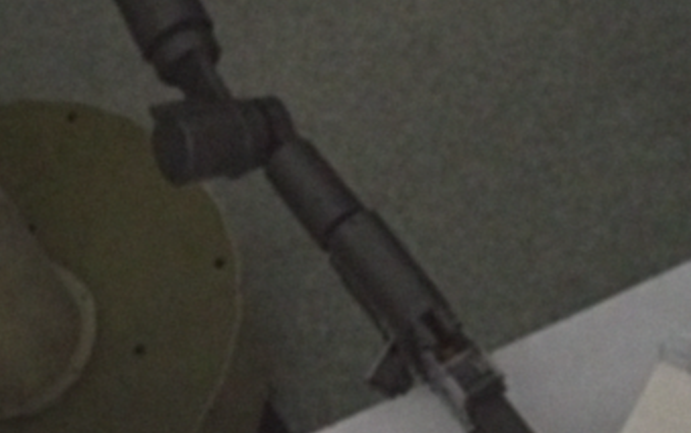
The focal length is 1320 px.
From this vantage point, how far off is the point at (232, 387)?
about 4.6 feet

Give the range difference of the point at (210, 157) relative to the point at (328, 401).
about -2.4 feet

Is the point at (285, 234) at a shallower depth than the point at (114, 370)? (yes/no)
no

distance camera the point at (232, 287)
about 4.7 feet

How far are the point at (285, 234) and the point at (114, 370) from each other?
about 1.7 feet

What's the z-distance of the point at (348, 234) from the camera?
about 3.1 feet

